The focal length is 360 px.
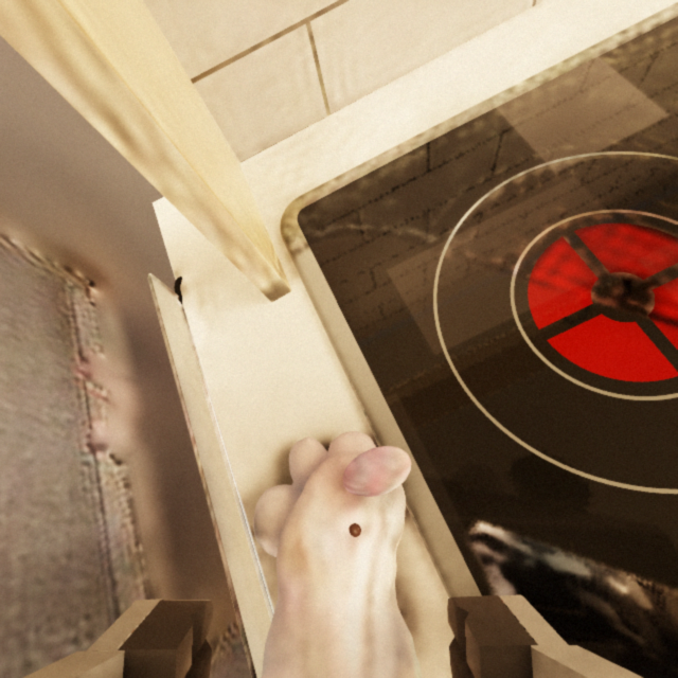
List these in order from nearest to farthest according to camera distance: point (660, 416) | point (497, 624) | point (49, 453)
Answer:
point (497, 624), point (660, 416), point (49, 453)

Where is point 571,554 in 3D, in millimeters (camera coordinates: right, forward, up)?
(58, 89, -54)

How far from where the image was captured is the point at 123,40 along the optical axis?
0.219 feet

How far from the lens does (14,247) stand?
10.28 inches

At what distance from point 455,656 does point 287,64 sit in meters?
0.18

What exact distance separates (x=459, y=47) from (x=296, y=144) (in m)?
0.08

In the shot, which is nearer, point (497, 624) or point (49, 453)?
point (497, 624)

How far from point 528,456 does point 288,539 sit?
6.7 cm

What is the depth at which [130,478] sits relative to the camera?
10.12 inches

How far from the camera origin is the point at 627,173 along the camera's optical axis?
0.12 m

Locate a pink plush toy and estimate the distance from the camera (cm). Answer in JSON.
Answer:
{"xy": [338, 581], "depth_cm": 7.7}

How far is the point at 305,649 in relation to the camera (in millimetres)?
73

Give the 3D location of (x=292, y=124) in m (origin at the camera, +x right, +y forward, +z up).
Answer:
(-0.020, 0.156, 0.094)

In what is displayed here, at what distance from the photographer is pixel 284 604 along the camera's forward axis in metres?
0.08

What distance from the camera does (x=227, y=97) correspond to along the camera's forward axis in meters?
0.14

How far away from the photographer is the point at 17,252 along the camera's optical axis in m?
0.26

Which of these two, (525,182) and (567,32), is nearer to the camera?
(525,182)

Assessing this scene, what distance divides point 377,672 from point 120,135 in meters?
0.12
